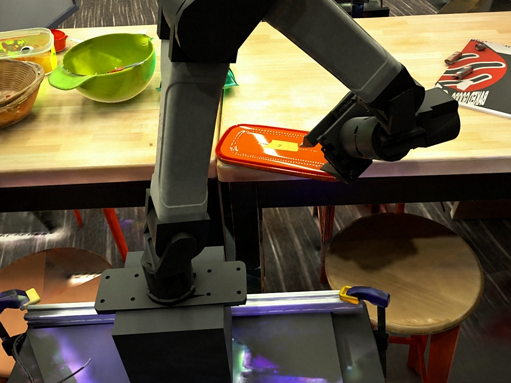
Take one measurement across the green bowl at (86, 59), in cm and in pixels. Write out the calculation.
Real size ≈ 19.0 cm
Edges: (55, 67), (155, 67)
Apparent size = 155 - 55 = 100 px
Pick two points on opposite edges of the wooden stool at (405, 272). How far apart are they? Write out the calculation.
Real size ≈ 32.0 cm
Edges: (354, 220), (460, 329)
Apparent size = sqrt((460 - 354)^2 + (329 - 220)^2) = 152 px
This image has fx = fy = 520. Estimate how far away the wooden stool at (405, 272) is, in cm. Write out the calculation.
Depth = focal length * real size / apparent size = 520 * 32.0 / 152 = 109.5 cm
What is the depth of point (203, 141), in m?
0.543
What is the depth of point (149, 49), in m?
1.092
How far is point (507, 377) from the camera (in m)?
1.589
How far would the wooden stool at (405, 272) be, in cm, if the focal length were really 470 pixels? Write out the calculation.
Depth = focal length * real size / apparent size = 470 * 32.0 / 152 = 98.9 cm
